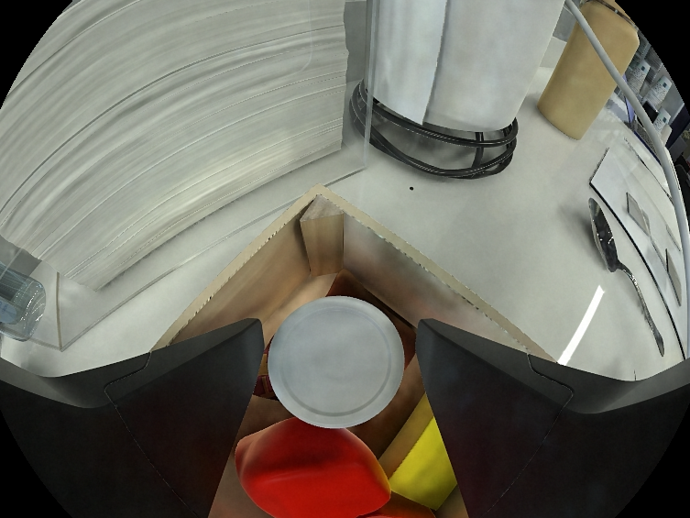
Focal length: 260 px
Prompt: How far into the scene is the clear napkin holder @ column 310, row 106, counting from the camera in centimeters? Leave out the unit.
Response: 11.9

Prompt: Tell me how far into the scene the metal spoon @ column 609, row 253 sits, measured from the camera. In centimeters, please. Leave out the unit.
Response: 16.0

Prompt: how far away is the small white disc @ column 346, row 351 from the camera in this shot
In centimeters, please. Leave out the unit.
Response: 7.3

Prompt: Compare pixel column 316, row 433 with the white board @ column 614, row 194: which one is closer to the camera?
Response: pixel column 316, row 433

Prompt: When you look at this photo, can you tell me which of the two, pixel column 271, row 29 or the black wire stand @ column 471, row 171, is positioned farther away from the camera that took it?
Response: black wire stand @ column 471, row 171

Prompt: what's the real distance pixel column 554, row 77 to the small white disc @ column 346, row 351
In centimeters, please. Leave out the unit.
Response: 42.4

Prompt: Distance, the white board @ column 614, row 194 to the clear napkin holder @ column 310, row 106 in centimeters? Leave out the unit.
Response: 37.2

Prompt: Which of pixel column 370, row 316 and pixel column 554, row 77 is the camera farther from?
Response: pixel column 554, row 77

